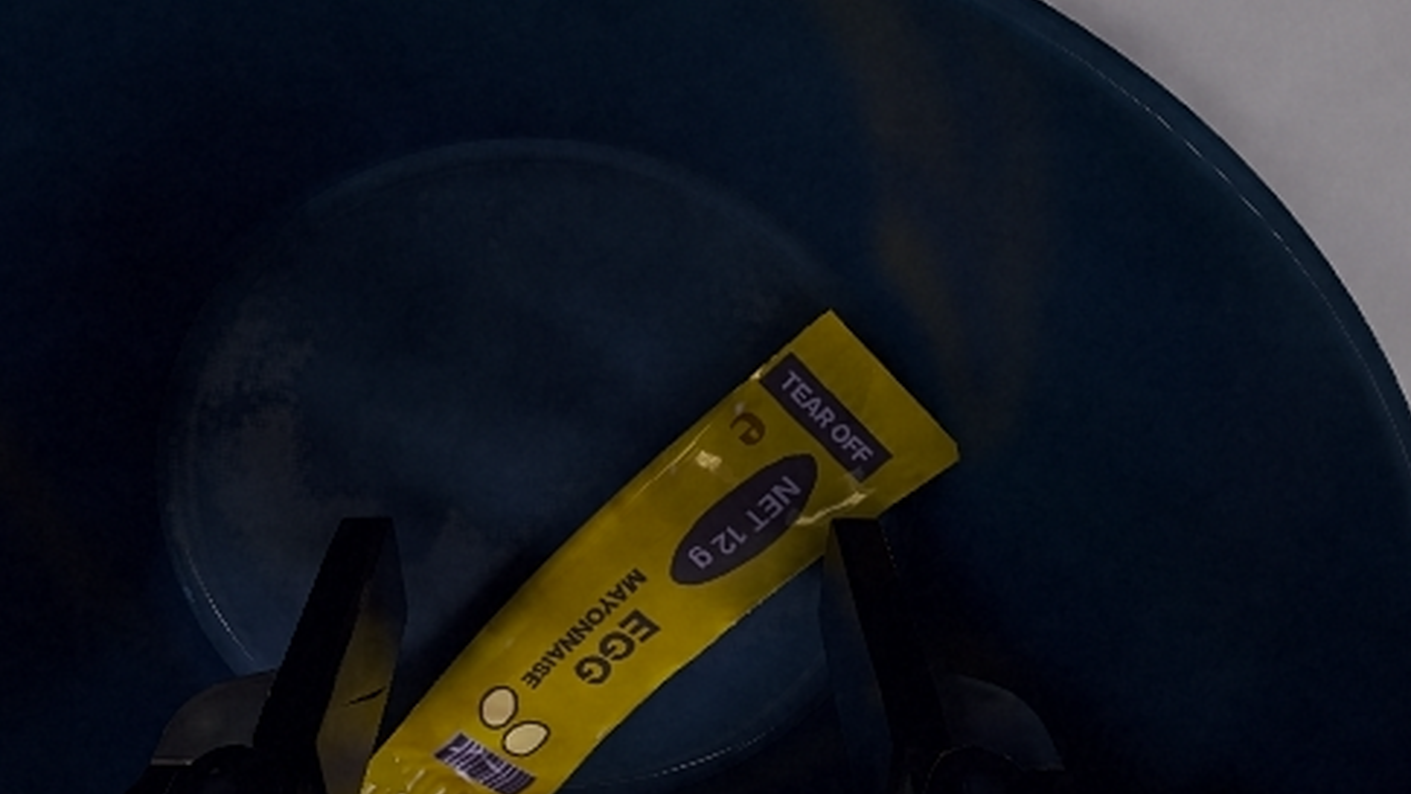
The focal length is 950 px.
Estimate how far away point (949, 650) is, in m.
0.14
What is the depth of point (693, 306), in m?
0.14
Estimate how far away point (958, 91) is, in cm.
7.6
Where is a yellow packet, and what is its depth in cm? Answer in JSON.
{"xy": [775, 498], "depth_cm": 13.6}
